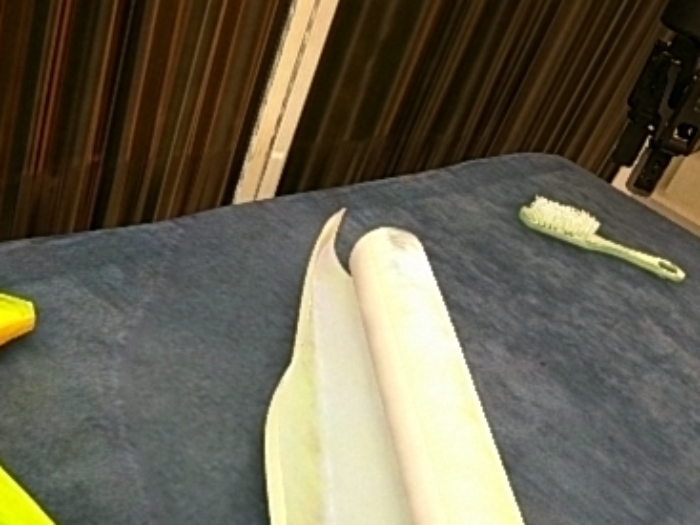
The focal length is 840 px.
Q: Say the depth of the green brush @ 561,228. (Unit: centimeters) A rough figure will do. Say it as you would aloud.
A: seventy-four centimetres
Q: Please determine how far apart the green brush @ 561,228 and the spot at 6,287 are. (Unit: centimeters) A rough figure will do. Say it as you would aloud.
A: forty-eight centimetres
Q: whats closer to the camera the spot at 20,512 or the spot at 639,426
A: the spot at 20,512
